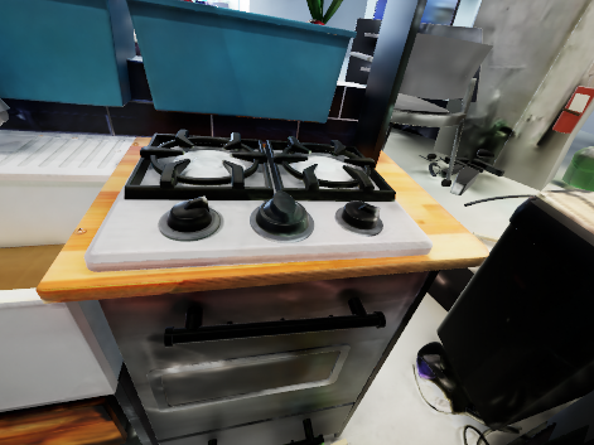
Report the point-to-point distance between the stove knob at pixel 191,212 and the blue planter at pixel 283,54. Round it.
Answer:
24 centimeters.
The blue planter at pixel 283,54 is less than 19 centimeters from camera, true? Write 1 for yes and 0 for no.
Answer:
0
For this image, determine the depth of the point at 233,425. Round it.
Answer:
46 centimeters.
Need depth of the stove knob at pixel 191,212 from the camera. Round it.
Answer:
23 centimeters.
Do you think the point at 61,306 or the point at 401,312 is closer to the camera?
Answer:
The point at 61,306.
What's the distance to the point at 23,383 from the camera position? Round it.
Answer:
25 centimeters.
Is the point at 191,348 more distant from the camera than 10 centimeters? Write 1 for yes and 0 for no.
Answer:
1
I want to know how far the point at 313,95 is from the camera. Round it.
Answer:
38 centimeters.
